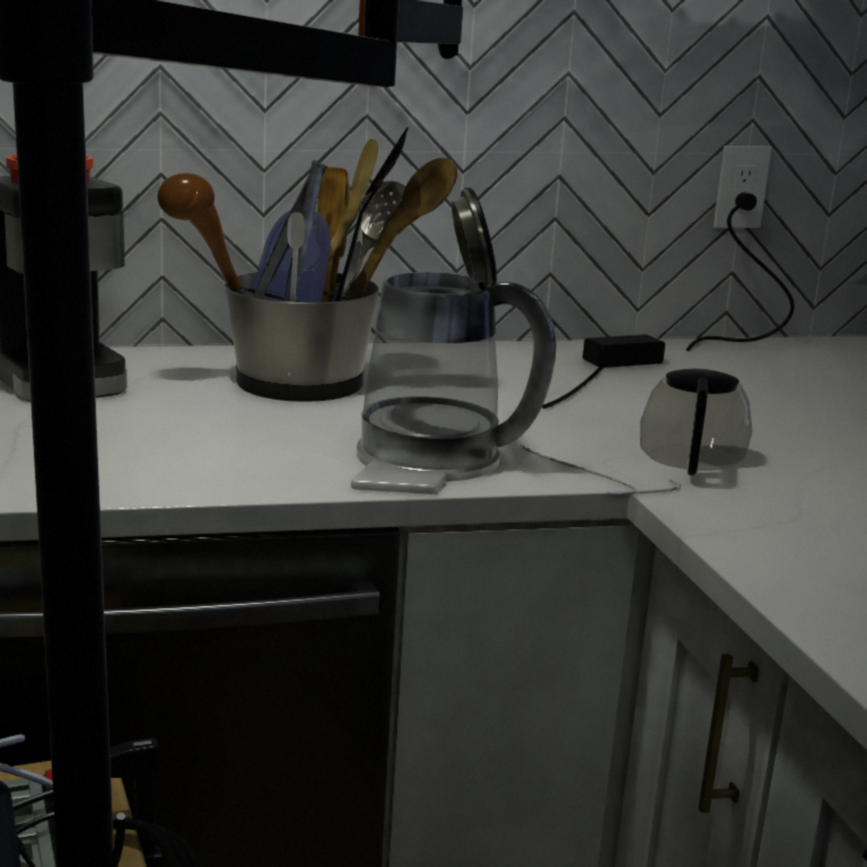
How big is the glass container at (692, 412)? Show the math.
Real span ≈ 12.1 cm
Edge pixels: (644, 407), (751, 436)
Span in pixels = √((751 - 644)² + (436 - 407)²) = 111 px
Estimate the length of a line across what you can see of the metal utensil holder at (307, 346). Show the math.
Real span ≈ 18.0 cm
Edge pixels: (232, 335), (369, 341)
Span in pixels = √((369 - 232)² + (341 - 335)²) = 137 px
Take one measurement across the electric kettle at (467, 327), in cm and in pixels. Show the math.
Real span ≈ 27.3 cm
Edge pixels: (444, 469), (485, 218)
Span in pixels = √((485 - 444)² + (469 - 218)²) = 254 px
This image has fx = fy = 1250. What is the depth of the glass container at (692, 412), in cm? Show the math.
Depth = focal length · real span / span in pixels = 1250 · 12.1 / 111 = 136.3 cm
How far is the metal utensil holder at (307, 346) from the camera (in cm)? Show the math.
Depth = focal length · real span / span in pixels = 1250 · 18.0 / 137 = 164.2 cm
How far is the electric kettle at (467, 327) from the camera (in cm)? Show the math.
Depth = focal length · real span / span in pixels = 1250 · 27.3 / 254 = 134.4 cm
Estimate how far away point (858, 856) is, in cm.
103.6
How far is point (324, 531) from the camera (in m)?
1.34
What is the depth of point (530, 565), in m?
1.39
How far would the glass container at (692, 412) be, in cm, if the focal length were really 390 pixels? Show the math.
Depth = focal length · real span / span in pixels = 390 · 12.1 / 111 = 42.5 cm
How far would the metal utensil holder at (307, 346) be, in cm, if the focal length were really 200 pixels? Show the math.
Depth = focal length · real span / span in pixels = 200 · 18.0 / 137 = 26.3 cm
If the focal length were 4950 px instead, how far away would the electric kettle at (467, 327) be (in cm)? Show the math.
Depth = focal length · real span / span in pixels = 4950 · 27.3 / 254 = 532.0 cm
